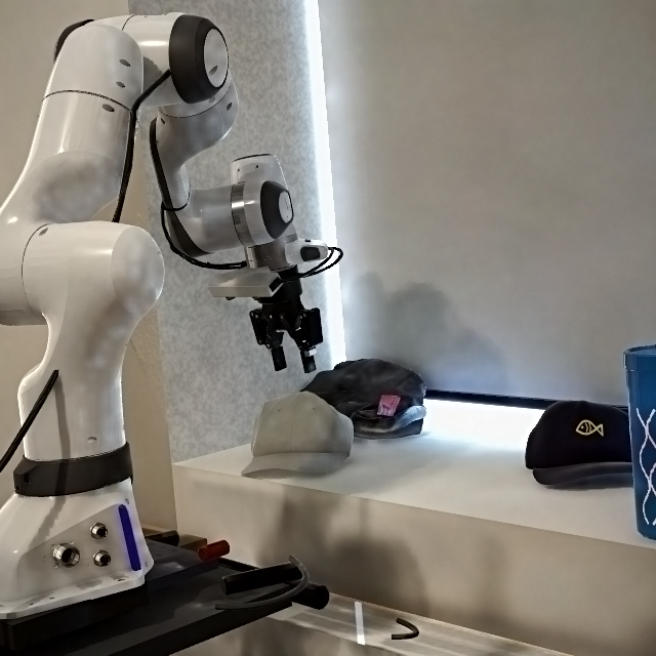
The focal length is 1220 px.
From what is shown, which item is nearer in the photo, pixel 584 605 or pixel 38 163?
pixel 38 163

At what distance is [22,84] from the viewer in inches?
86.21

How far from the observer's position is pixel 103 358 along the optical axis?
4.238ft

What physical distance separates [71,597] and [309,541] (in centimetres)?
59.4

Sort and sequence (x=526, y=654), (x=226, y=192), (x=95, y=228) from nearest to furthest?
(x=95, y=228)
(x=526, y=654)
(x=226, y=192)

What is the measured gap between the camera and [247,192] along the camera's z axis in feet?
5.914

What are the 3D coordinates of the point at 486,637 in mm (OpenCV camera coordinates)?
(203, 397, 1569)

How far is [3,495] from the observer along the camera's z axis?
8.017 ft

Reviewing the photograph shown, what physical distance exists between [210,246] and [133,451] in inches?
17.88

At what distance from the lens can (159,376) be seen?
6.603 ft

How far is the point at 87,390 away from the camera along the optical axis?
1.293 m

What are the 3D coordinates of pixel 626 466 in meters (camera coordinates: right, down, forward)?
(0.407, 0.189, 1.663)

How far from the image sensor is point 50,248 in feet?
4.161

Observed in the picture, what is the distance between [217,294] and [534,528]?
2.181 feet

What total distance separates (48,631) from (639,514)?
67.8cm

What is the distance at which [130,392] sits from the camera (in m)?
2.077

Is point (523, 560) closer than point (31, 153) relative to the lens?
No
